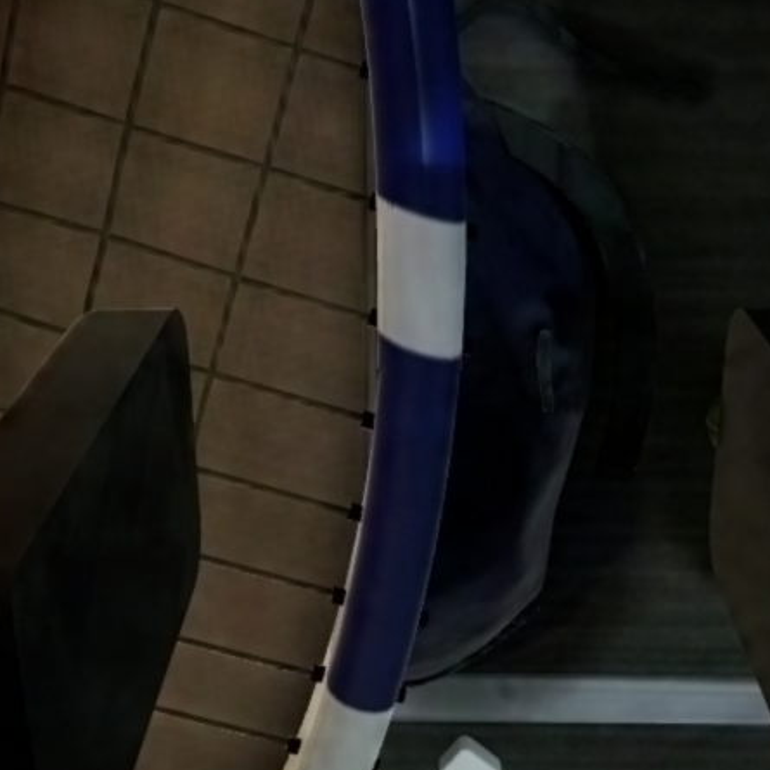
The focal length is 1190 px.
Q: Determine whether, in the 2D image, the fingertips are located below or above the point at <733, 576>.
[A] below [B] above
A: B
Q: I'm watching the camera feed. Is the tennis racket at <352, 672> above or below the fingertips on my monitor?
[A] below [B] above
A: A
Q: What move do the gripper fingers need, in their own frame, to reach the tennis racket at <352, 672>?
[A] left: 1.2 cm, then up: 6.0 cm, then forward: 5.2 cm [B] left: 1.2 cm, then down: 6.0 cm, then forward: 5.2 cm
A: B
